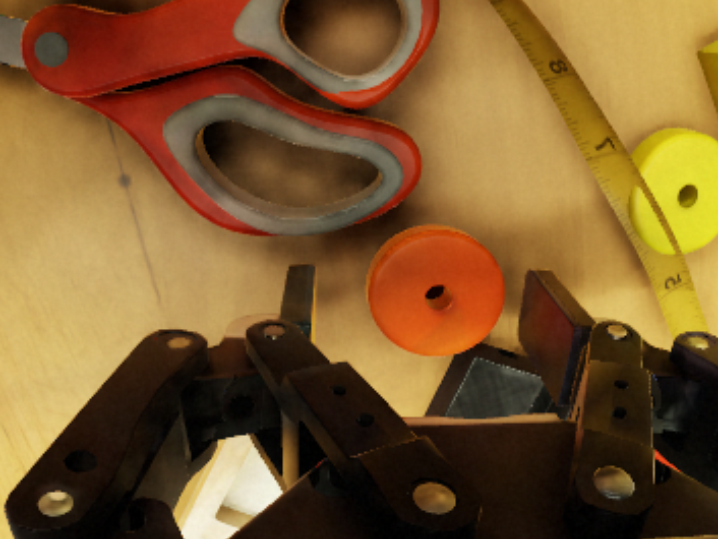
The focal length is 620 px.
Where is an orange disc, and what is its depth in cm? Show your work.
Position in the image: (444, 261)
Opposite edges: (366, 290), (503, 290)
Apparent size = 503 - 366 = 137 px
Physical size ≈ 3.8 cm
Depth = focal length · physical size / apparent size = 620 · 3.8 / 137 = 17.2 cm
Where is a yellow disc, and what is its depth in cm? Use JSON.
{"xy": [666, 157], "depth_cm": 15.0}
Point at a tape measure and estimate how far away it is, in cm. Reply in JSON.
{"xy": [529, 31], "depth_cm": 14.4}
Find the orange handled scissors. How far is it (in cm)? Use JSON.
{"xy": [245, 27], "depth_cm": 14.1}
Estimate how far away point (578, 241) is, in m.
0.170
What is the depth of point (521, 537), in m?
0.072
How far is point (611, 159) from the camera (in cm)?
15.4
